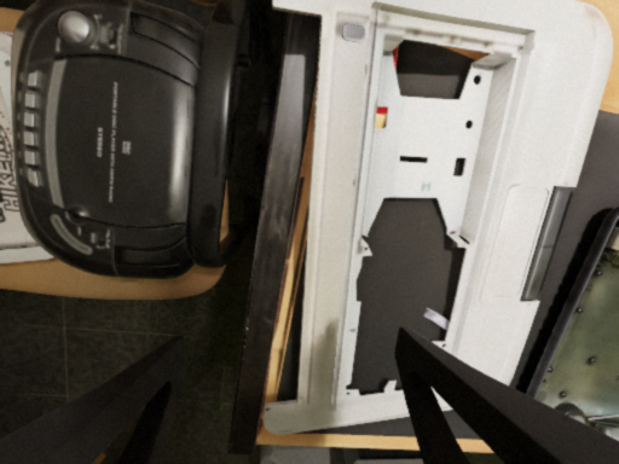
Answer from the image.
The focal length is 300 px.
is it lined up with pixel <296, 154> within 0.04 m or not No.
To grab pixel <445, 68>, do I steer left or right? right
By how much should the gripper move forward to bring its tips level with pixel <445, 68> (m)? 0.110
In this image, how far are the gripper's fingertips from pixel <601, 177> (m)? 0.243
Would a 0.2 m advance of the TCP along its approach vector fall short of pixel <296, 154>? No.
